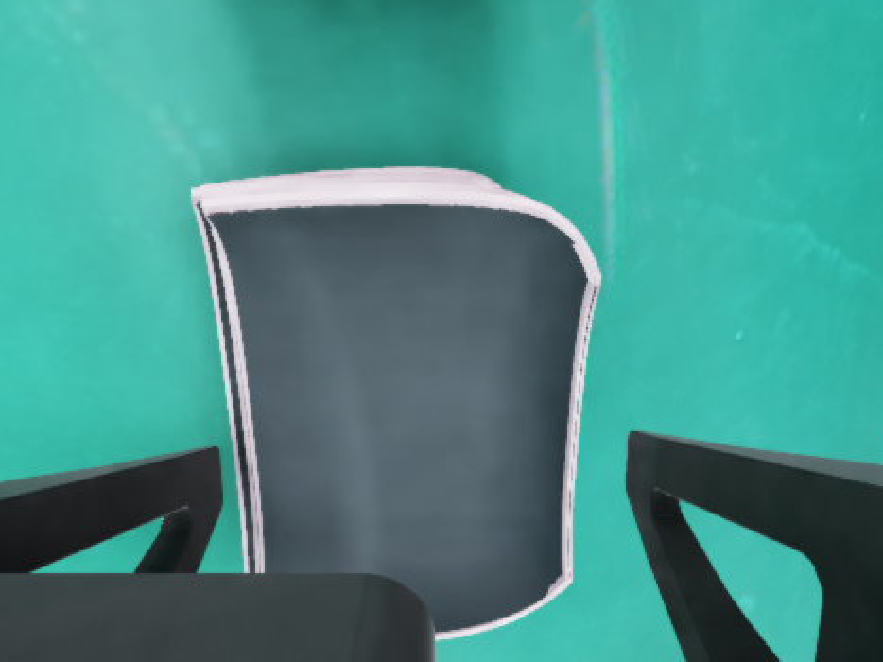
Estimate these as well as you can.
**Sighting down the gripper, is pixel (490, 515) within 0.011m of that line? (yes/no)**
no

**What planar nudge makes the fingers point straight at pixel (498, 521) (metres)?**
0.017m to the right, then 0.017m down

**Where is pixel (734, 154) left-right relative to the gripper fingers, and how far (metres)?**
0.101m to the right

**How far ahead, along the approach direction, is pixel (490, 515) from the gripper fingers (metres)?**
0.006m

**Identify whether the end effector should move up or down in the wrist image to point at pixel (734, 154).**
up

